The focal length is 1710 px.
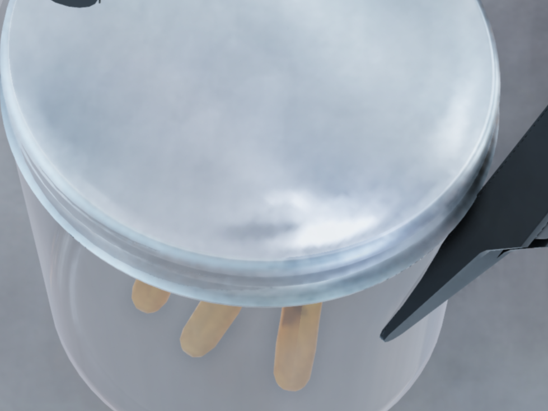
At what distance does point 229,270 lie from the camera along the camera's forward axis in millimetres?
297

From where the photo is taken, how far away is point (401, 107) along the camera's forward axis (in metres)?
0.314

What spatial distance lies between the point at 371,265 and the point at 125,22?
0.212 ft

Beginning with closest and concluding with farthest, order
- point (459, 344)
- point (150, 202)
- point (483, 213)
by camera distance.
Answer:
point (150, 202) → point (483, 213) → point (459, 344)

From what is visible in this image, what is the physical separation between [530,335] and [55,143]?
0.153 metres

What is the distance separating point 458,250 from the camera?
0.325 meters

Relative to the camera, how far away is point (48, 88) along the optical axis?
31.0cm

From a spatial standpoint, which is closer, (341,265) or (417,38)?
(341,265)

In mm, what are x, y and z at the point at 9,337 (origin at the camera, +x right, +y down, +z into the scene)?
(-63, 31, 405)

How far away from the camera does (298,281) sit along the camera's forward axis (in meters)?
0.302

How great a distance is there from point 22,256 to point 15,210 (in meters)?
0.013

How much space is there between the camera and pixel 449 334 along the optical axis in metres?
0.411

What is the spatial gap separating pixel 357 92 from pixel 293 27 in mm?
18

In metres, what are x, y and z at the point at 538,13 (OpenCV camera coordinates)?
(0.071, -0.052, 0.463)

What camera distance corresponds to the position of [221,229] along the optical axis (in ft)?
0.980

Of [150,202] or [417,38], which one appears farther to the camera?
[417,38]

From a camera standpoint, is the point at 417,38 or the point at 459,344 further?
the point at 459,344

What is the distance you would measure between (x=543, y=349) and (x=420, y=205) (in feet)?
0.385

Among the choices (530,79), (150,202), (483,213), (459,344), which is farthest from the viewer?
(530,79)

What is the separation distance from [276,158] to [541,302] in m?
0.131

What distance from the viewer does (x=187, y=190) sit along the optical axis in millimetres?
302

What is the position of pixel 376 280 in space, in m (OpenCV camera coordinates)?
(0.019, 0.014, 0.310)

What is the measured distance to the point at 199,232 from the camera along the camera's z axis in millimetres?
298
